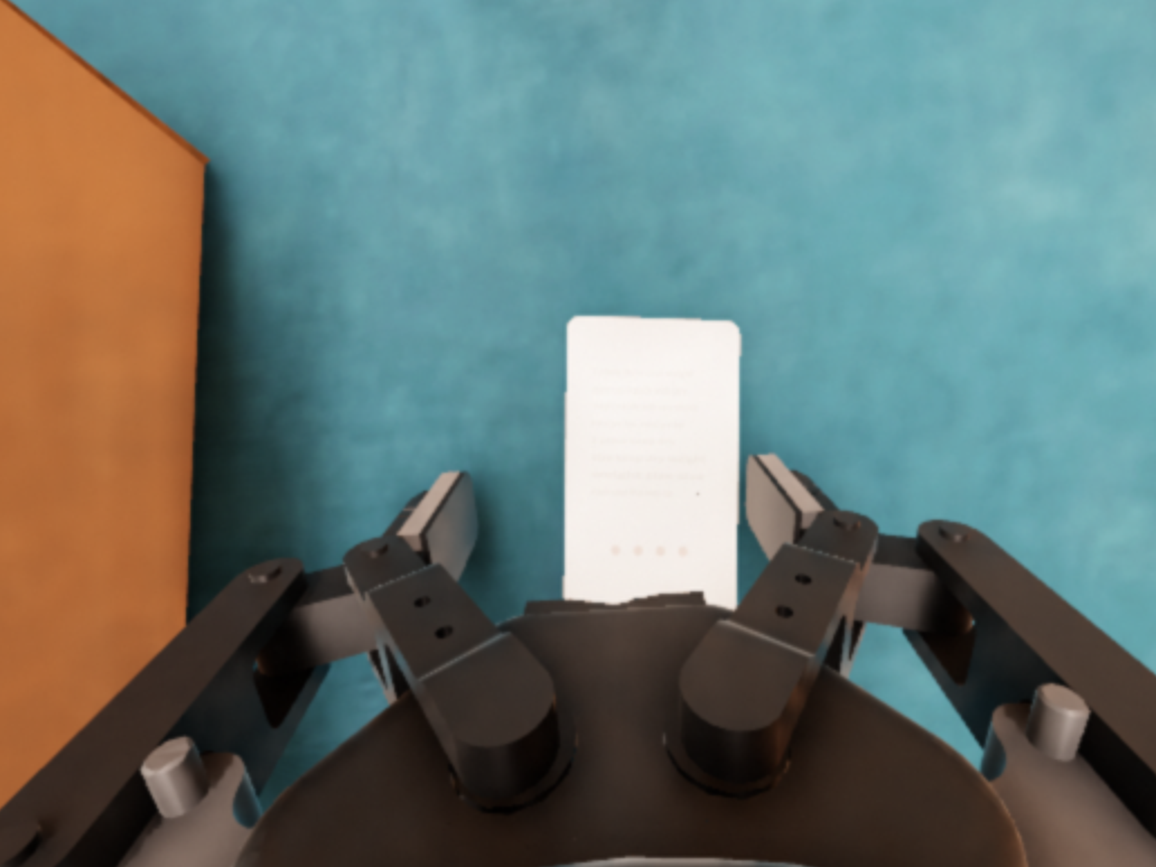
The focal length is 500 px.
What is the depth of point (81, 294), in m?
0.12
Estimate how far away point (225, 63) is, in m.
0.17
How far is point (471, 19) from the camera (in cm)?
16.8
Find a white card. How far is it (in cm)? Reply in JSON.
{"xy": [639, 455], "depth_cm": 16.4}
